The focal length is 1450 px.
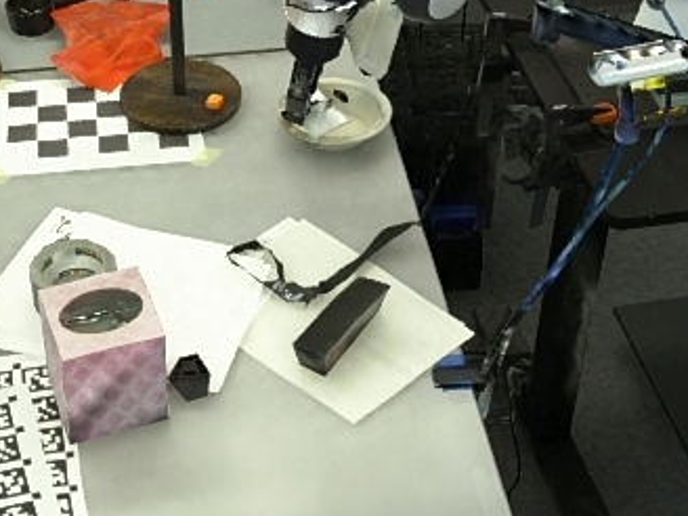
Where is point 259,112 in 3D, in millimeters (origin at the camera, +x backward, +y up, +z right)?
(-2027, 204, -119)

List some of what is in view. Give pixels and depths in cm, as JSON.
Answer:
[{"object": "paper sheets", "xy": [416, 326], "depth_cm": 170.8}, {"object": "checkerboard paper", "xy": [84, 131], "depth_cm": 197.9}, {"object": "pink tissue box", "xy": [97, 395], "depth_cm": 152.4}, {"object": "black lanyard", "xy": [286, 290], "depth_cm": 174.1}, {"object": "crumpled orange-red sheet", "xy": [114, 34], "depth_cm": 210.3}]

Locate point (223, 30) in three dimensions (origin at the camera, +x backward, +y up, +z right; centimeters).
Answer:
(-217.1, 34.2, -18.1)

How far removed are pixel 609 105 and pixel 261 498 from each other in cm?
75.4

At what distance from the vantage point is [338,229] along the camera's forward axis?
184.1 cm

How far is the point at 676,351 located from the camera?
261.8 cm

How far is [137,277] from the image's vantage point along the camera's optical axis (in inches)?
61.77

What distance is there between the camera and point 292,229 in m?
1.83

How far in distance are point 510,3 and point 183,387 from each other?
874 mm

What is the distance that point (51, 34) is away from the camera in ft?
7.05

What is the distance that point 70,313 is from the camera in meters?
1.52

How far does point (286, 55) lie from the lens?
2.14 m

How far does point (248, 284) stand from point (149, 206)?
0.676 feet

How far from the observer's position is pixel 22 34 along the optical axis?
2142mm
